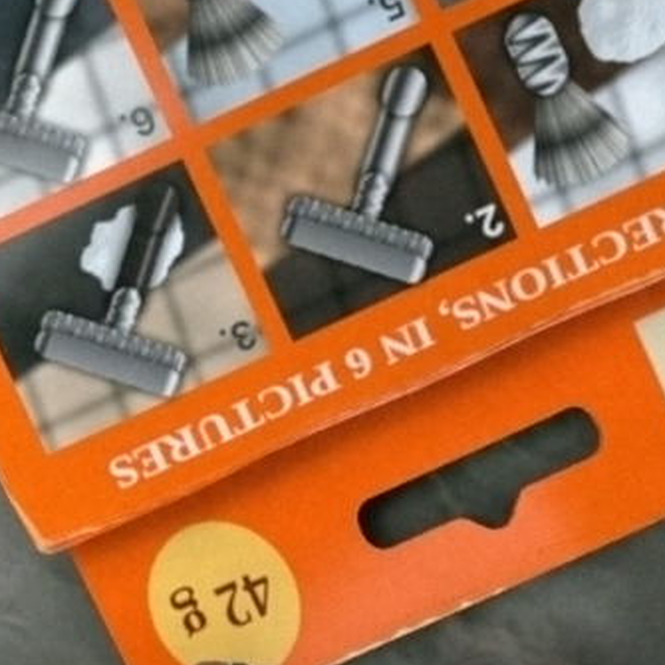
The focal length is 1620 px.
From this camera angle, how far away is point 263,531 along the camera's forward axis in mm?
195

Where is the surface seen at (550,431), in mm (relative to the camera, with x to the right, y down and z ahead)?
(28, 13, 206)

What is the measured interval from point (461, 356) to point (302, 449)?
2.5cm

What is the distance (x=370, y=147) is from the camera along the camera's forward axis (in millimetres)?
182

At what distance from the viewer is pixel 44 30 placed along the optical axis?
0.599ft

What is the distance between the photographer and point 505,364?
0.640 ft

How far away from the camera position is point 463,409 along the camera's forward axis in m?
0.195

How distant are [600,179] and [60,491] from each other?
69 mm

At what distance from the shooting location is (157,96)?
0.597 feet

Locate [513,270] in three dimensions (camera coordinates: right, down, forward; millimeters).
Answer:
(20, -7, 182)

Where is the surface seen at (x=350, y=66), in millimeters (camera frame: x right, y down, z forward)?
(2, -29, 182)

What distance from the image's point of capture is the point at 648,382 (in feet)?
0.641

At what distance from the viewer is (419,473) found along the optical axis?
0.640 feet

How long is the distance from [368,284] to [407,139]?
1.7cm

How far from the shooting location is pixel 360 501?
0.195 metres
